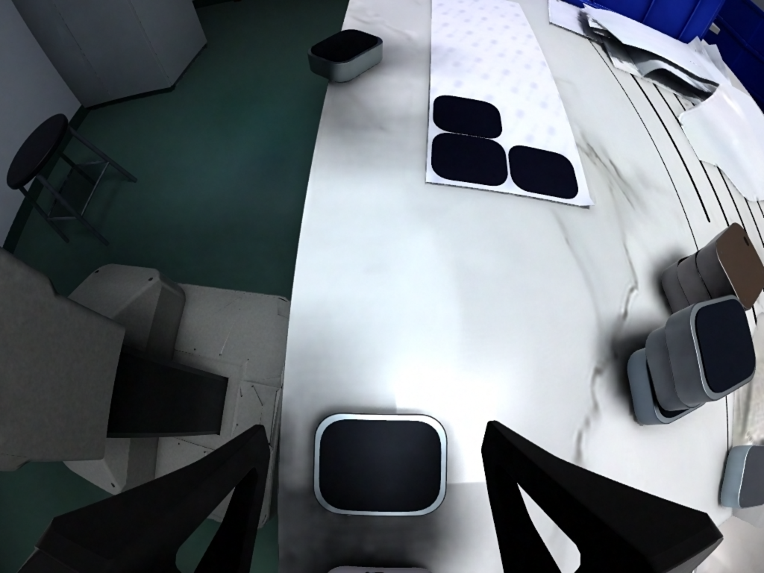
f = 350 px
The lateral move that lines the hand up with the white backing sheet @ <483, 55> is 10.1 cm to the right.
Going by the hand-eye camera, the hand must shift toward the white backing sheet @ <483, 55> up.
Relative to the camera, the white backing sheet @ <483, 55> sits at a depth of 26.3 cm.
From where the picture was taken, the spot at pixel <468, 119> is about 22.5 cm away.
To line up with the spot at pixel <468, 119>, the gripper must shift right.
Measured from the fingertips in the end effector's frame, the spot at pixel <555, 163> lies 12.8 cm to the right, 9.6 cm up and 14.5 cm forward.
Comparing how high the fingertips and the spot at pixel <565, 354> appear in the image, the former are lower.
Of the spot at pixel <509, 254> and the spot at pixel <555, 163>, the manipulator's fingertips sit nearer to the spot at pixel <509, 254>.
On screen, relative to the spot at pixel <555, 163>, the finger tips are lower.
